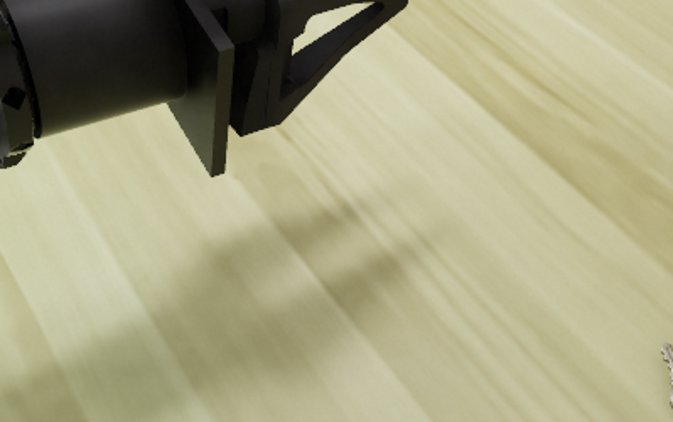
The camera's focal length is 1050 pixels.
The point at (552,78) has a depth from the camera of 56.7 cm.
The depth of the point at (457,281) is 48.1 cm.
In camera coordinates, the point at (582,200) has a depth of 50.1 cm.
